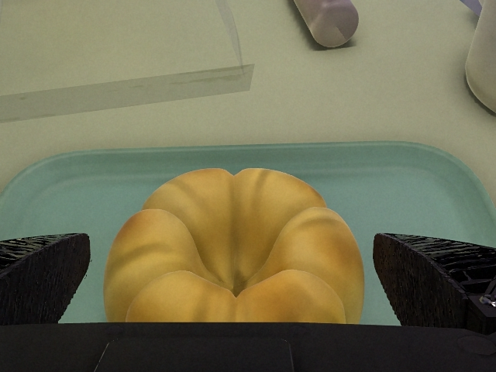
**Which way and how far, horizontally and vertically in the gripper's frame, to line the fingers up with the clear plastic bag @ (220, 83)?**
1.0 centimeters left, then 4.8 centimeters up

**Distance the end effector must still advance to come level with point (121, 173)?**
roughly 7.1 centimeters

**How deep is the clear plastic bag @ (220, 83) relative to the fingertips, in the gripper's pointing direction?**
roughly 12.1 centimeters

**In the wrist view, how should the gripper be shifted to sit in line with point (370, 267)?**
5.7 centimeters right, then 2.4 centimeters down

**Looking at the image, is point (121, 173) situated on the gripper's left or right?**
left

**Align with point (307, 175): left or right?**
right

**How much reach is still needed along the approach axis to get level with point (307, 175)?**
roughly 7.2 centimeters

